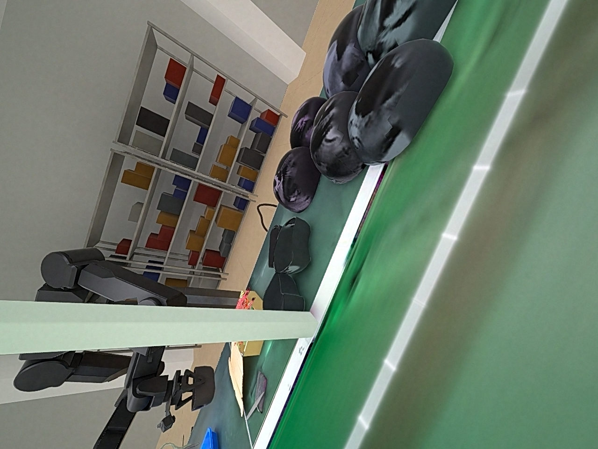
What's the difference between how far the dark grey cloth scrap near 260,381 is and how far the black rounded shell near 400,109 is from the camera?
207 millimetres

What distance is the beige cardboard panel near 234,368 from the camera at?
663 millimetres

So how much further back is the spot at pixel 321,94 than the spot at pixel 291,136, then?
99 millimetres

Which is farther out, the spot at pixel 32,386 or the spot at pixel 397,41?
the spot at pixel 32,386

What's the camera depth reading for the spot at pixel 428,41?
332 millimetres

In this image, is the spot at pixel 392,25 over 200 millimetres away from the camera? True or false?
true

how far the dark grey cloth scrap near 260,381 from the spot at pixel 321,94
984 millimetres

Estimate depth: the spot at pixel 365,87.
390 millimetres

